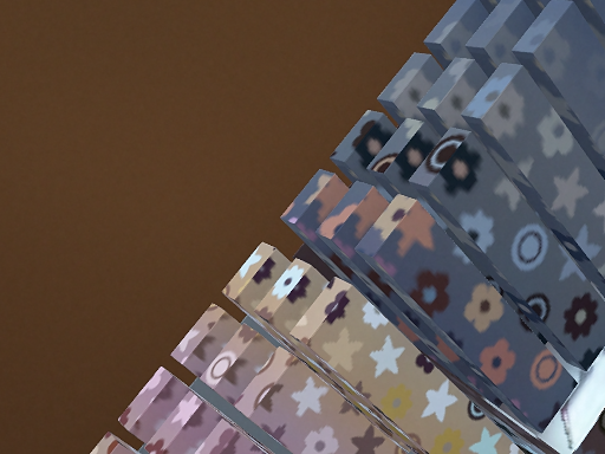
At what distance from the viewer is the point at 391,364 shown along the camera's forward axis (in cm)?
40.4

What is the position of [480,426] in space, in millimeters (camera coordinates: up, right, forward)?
(-87, 77, 437)

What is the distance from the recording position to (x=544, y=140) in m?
0.417

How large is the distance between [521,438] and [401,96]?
0.525 feet

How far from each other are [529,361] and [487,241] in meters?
0.064

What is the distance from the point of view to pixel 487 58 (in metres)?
0.434

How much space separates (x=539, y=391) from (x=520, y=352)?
25mm

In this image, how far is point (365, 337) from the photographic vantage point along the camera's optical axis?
0.394m

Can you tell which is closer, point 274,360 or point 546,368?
point 274,360

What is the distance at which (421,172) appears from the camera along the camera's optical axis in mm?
400

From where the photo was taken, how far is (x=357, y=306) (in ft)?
1.275

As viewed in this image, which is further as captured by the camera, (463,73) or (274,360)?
(463,73)

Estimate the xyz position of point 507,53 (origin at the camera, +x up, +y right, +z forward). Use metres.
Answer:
(0.075, 0.089, 0.436)

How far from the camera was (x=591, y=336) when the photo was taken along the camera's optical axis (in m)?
0.458

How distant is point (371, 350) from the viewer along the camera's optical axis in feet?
1.302

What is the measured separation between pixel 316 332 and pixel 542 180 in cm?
12.0

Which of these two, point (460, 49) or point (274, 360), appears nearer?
point (274, 360)
